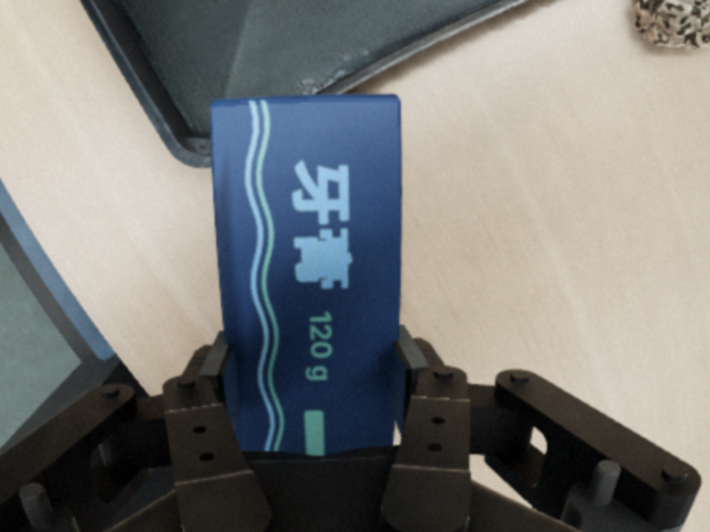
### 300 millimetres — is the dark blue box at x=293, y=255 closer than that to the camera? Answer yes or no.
yes

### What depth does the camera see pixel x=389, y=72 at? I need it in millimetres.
222

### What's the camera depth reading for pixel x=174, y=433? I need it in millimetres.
77

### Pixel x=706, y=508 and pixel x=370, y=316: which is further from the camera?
pixel x=706, y=508

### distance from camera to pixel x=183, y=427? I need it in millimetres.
79

